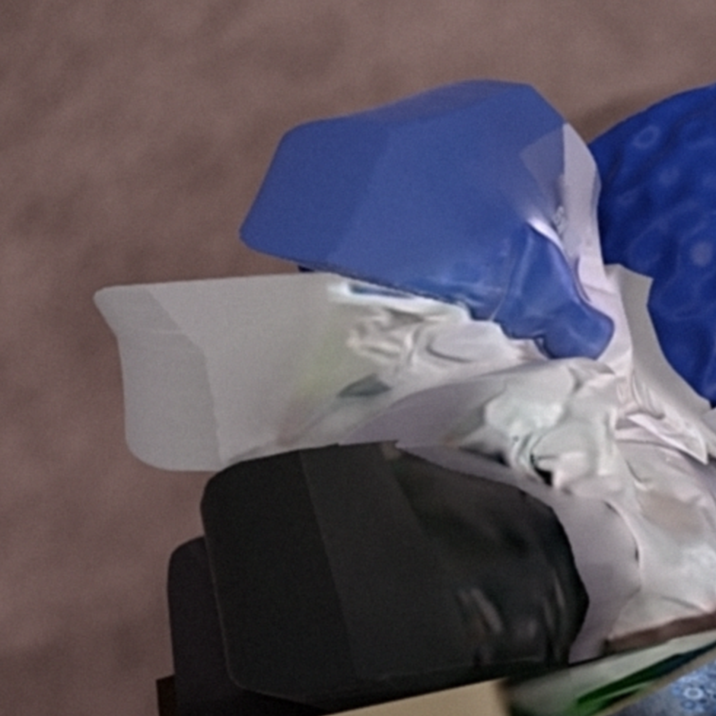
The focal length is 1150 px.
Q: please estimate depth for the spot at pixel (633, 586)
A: 42.5 inches, roughly.
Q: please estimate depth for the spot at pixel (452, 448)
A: 46.1 inches, roughly.
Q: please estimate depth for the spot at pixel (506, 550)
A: 44.2 inches, roughly.
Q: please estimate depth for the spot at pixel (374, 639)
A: 44.6 inches, roughly.
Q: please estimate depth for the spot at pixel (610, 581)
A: 43.3 inches, roughly.
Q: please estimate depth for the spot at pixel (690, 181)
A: 60.0 inches, roughly.
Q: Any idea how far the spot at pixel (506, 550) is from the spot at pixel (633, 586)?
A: It's about 5.0 inches.
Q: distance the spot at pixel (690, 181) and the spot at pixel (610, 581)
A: Just about 25.8 inches.
